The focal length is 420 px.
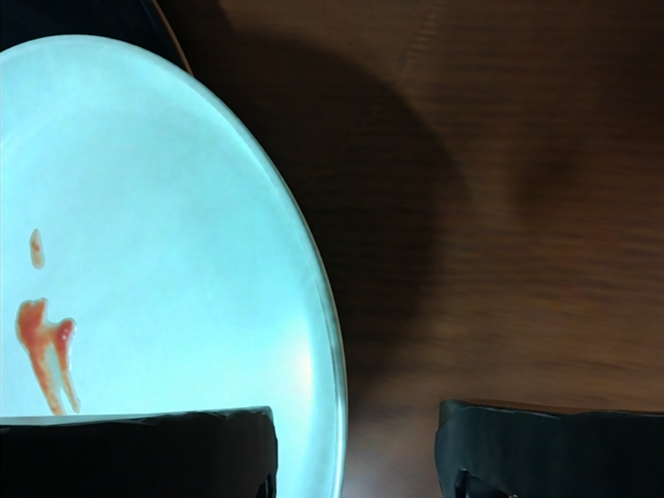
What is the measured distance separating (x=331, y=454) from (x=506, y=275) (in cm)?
7.6

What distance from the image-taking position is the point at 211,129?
11.5 centimetres

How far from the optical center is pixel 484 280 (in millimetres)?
133

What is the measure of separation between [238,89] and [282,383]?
0.099 meters

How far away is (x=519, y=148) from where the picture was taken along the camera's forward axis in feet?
0.425

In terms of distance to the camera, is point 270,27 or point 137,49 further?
point 270,27

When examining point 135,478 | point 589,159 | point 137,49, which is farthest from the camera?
point 589,159

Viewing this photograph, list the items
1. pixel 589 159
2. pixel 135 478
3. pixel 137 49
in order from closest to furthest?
1. pixel 135 478
2. pixel 137 49
3. pixel 589 159

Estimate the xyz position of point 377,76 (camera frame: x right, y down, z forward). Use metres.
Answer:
(0.015, -0.056, 0.136)

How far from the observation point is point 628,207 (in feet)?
0.410

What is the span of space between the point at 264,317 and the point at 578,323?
0.313 feet

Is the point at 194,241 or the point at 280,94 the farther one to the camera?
the point at 280,94

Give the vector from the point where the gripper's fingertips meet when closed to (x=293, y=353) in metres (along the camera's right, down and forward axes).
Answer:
(-0.014, -0.008, 0.036)

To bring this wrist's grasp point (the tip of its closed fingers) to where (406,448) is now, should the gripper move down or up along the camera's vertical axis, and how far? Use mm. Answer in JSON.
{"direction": "down", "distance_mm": 32}

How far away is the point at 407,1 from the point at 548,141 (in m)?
0.062

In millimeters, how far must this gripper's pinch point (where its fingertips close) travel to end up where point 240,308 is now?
54

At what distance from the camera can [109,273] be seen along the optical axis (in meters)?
0.133

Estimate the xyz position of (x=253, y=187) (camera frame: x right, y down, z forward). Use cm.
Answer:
(-2.1, -1.6, 11.2)

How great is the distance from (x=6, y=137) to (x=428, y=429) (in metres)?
0.176

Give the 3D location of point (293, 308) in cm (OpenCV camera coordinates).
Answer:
(-1.0, 1.6, 10.9)

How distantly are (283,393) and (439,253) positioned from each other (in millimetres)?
65

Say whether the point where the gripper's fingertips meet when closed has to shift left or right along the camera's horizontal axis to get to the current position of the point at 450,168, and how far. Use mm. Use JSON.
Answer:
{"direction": "right", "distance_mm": 33}

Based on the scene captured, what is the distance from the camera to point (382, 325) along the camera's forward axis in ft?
0.459

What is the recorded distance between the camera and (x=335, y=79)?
5.46 inches

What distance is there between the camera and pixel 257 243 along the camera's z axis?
11.2 cm

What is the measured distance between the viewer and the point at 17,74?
127mm

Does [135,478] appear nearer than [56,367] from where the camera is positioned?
Yes
